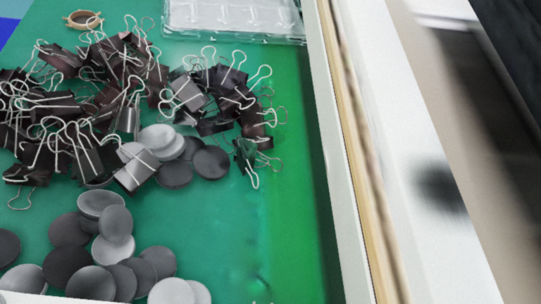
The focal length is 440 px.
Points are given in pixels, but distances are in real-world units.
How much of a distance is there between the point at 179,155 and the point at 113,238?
0.406 ft

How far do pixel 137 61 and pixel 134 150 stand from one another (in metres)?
0.146

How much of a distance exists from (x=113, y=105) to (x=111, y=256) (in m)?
0.168

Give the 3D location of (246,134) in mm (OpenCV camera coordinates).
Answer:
(-28, -21, 512)

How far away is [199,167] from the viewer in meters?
0.468

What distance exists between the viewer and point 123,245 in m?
0.400

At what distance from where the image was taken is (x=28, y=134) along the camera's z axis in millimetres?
455

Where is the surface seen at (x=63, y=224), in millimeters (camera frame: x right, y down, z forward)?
(-193, 68, 405)

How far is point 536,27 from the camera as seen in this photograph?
0.212 m

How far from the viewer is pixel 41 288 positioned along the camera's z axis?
364mm

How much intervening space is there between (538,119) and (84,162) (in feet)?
1.201

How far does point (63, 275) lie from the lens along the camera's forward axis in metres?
0.369

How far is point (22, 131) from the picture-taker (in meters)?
0.454

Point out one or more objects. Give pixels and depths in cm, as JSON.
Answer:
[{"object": "disc", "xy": [116, 214], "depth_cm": 40.0}, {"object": "black binder clip", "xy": [96, 158], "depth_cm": 40.0}]

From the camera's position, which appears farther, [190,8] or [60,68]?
[190,8]

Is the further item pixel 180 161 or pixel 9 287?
pixel 180 161

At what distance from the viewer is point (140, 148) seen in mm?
460

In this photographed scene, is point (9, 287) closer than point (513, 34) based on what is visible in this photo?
No
